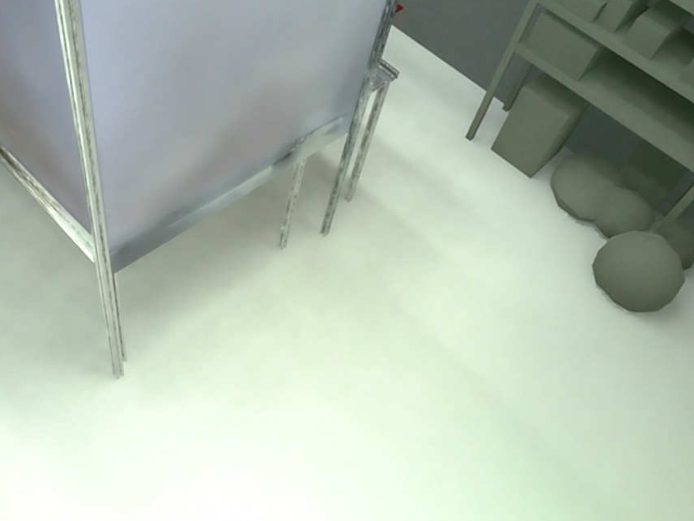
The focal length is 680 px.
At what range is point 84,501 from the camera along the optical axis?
7.298ft

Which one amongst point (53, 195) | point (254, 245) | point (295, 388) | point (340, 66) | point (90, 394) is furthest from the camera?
point (254, 245)

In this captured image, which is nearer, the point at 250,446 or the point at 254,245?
the point at 250,446

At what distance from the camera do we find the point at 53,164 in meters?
1.849

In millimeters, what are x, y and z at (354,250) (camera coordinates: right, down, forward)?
(33, -44, 3061)

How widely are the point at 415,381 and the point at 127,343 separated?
3.720ft

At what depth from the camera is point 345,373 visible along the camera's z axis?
2692 mm

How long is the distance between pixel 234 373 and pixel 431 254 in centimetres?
108.8

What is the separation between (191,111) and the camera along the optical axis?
1.769 m

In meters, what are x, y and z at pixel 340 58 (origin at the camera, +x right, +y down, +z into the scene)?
(-0.020, -0.644, 2.167)

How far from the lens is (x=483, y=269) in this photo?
10.342 feet

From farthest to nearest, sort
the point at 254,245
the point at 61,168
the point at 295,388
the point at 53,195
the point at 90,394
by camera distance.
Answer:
the point at 254,245, the point at 295,388, the point at 90,394, the point at 53,195, the point at 61,168

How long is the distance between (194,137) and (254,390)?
1.098 meters

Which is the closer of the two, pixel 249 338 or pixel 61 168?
pixel 61 168

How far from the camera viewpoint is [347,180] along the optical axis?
3.305 m

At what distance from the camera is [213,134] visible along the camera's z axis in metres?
1.916

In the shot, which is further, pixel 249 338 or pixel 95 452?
pixel 249 338

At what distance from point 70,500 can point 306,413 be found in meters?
0.852

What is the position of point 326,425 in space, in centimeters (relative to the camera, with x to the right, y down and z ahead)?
(-7.6, 62.1, 255.0)

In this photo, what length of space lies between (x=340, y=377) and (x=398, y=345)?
297 millimetres

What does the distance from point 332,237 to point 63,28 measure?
1871mm

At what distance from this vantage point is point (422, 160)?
3496 mm

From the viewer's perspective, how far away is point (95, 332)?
2578 millimetres
